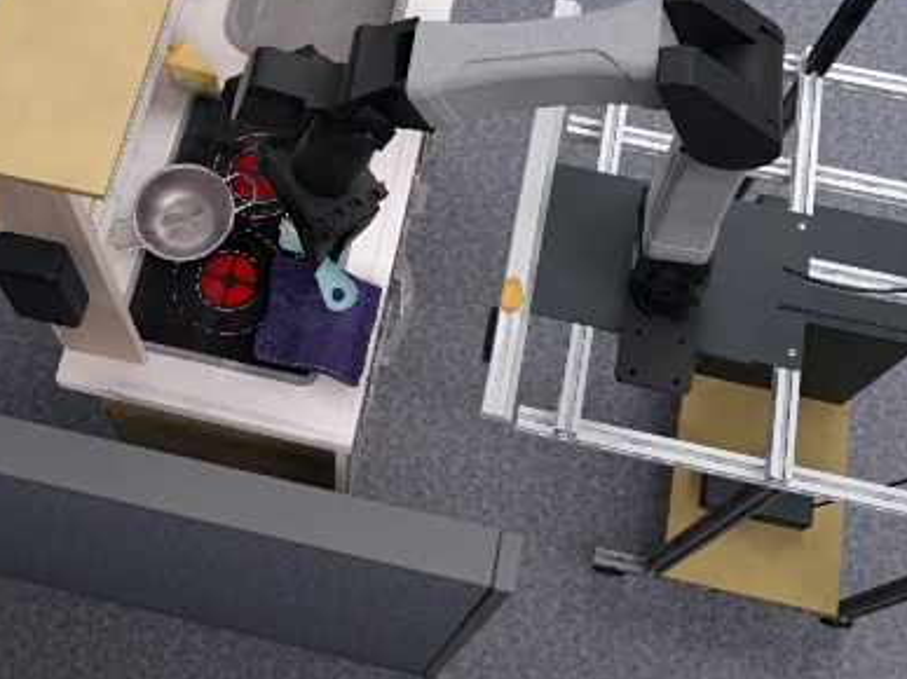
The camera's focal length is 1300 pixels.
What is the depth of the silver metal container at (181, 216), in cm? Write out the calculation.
Real size ≈ 9.4 cm
Opposite edges: (175, 259), (190, 164)
Apparent size = √((190 - 175)² + (259 - 164)²) = 96 px
Distance from the camera = focal length · real size / apparent size = 1300 · 9.4 / 96 = 127.3 cm
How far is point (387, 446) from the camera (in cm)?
182.3
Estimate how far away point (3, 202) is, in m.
0.913
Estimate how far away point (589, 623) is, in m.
1.725
